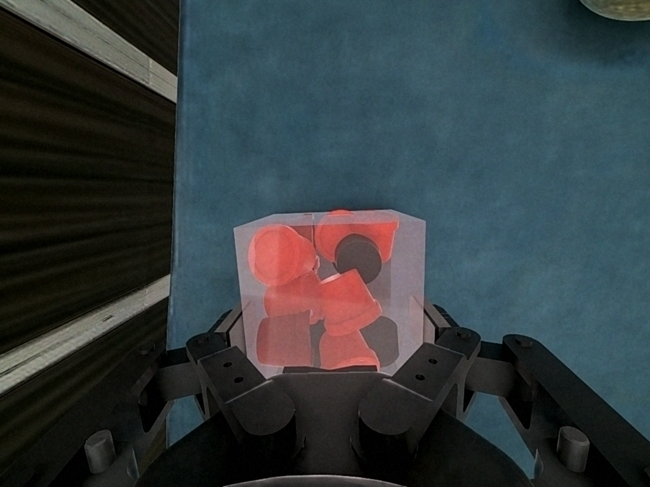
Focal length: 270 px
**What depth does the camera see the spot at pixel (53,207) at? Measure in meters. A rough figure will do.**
0.42

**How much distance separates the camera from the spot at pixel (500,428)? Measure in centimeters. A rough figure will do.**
22

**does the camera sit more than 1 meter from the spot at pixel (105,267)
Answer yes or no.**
no

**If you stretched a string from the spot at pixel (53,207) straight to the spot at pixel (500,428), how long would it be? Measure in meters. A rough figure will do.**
0.63

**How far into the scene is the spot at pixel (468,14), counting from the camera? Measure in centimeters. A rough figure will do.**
17

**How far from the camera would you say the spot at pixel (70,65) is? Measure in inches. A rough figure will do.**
16

